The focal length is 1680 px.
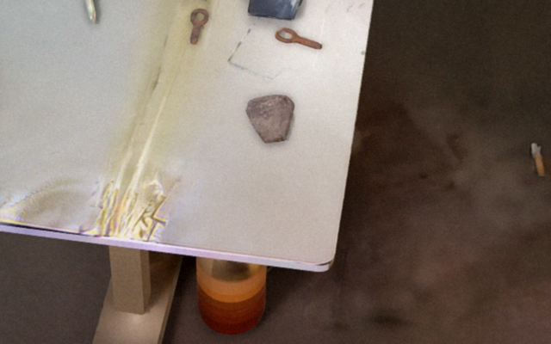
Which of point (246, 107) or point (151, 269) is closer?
point (246, 107)

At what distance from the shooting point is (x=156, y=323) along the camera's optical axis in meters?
2.09

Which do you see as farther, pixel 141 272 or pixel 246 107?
pixel 141 272

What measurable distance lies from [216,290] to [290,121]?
35.5 cm

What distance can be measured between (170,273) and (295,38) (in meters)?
0.44

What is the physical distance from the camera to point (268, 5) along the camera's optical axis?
1.85 metres

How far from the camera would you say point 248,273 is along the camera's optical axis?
2.01 m

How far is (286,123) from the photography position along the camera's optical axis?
5.740ft

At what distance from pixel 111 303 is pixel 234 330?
158mm

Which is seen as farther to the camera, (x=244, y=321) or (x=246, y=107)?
(x=244, y=321)

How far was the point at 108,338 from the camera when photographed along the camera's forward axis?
2.07 metres

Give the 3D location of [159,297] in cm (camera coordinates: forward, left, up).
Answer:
(211.3, 14.5, -15.7)

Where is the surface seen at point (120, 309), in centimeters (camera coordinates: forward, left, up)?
(209.1, 19.3, -17.0)

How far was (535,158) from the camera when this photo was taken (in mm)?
2296

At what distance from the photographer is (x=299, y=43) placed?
5.985ft

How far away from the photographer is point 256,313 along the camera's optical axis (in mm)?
2094

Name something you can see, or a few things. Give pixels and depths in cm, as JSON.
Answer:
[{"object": "cigarette butt", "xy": [540, 165], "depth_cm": 228.6}]

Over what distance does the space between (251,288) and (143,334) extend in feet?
0.50
